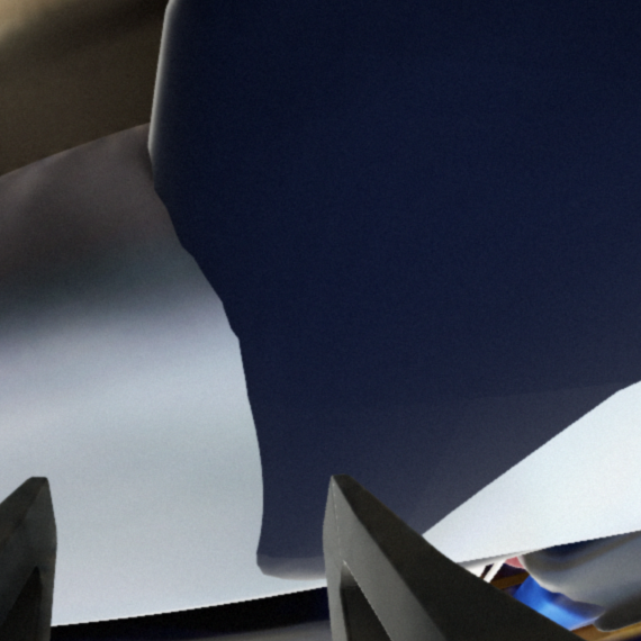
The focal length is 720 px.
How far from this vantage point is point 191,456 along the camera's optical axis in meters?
0.204

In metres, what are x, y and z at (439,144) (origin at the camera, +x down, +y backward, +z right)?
(-0.032, -0.128, 0.022)

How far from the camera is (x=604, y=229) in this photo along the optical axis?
0.152 meters

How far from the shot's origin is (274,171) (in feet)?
0.436

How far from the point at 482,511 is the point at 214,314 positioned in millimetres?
147

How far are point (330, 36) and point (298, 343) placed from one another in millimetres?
74

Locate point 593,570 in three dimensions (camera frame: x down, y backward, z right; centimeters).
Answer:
(17.9, -49.0, 20.7)

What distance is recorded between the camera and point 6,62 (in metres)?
0.212

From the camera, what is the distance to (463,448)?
0.216 metres

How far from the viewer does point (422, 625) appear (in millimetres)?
71

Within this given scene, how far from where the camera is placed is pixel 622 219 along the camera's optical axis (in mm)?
150

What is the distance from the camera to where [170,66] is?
0.435ft

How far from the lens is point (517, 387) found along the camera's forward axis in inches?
7.67

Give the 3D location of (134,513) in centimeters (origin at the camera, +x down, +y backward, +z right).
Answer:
(6.3, -22.6, -6.0)
